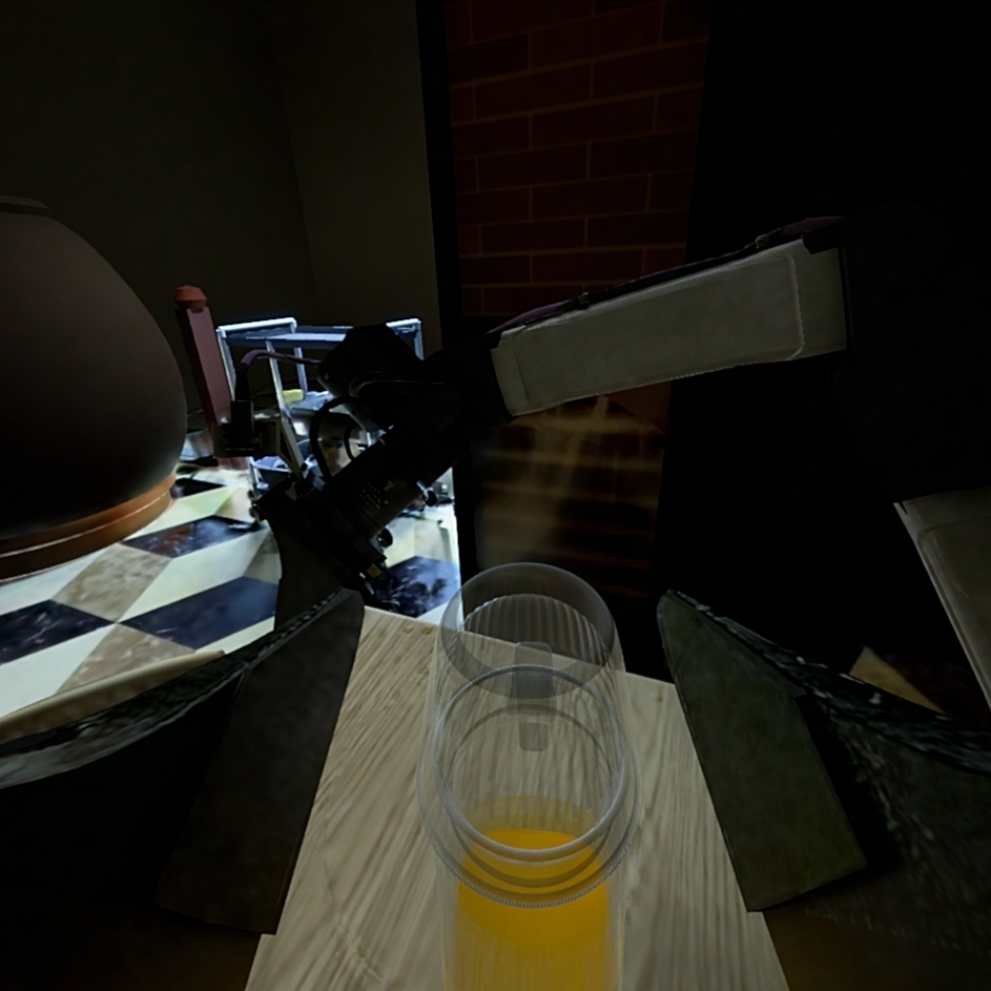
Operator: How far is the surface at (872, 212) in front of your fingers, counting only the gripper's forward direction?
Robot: about 12.2 cm
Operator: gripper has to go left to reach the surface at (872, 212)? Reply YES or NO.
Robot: NO
